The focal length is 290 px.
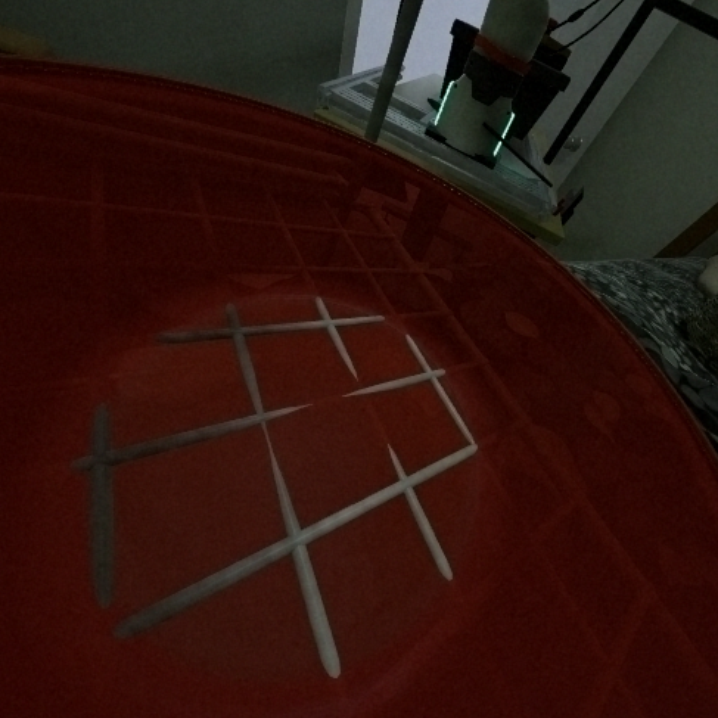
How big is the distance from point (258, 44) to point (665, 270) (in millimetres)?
1740

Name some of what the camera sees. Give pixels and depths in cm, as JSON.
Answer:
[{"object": "white wire shelf rack", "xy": [148, 619], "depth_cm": 5.0}, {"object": "red bowl", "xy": [86, 217], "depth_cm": 5.9}]

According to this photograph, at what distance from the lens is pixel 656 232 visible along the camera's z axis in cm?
109.7

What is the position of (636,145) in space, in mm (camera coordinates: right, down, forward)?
(1365, -1032, 1103)

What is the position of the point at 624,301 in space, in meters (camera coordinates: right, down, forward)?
(0.525, -0.114, 0.459)

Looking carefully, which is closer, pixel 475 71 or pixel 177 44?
pixel 475 71

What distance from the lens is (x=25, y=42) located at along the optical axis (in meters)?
0.871

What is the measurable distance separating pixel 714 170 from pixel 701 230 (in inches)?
11.40

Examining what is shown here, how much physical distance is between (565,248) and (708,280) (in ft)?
3.648

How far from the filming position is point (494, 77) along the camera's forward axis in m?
0.473

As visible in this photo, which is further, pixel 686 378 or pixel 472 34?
pixel 472 34

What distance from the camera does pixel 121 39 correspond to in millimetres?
1161

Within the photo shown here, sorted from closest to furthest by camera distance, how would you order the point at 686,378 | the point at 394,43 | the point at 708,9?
the point at 394,43
the point at 686,378
the point at 708,9

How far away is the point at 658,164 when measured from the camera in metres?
1.046

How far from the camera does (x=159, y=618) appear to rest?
0.166 ft

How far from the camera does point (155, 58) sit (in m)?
1.214

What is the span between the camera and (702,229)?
34.50 inches

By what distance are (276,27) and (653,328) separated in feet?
5.615
